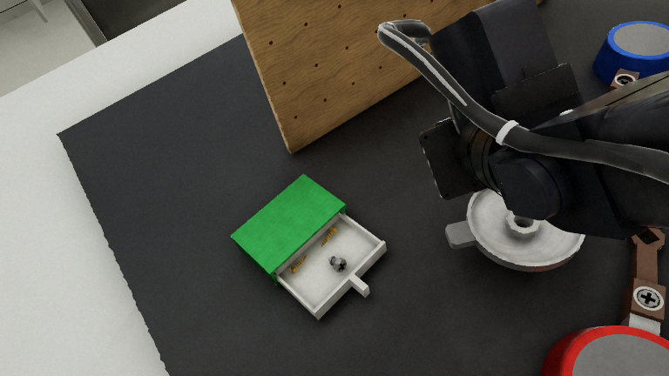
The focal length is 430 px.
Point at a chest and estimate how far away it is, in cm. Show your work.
Location: (303, 235)
Endpoints: (268, 203), (363, 295)
Size in the image = √((363 − 268)² + (295 − 203)²) = 132 px
Real size ≈ 16.7 cm
Depth = focal length × real size / size in the image = 430 × 16.7 / 132 = 54.4 cm
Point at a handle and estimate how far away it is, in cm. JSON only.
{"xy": [644, 255], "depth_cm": 44.8}
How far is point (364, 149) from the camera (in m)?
0.633
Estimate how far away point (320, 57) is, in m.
0.570
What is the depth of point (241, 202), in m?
0.612
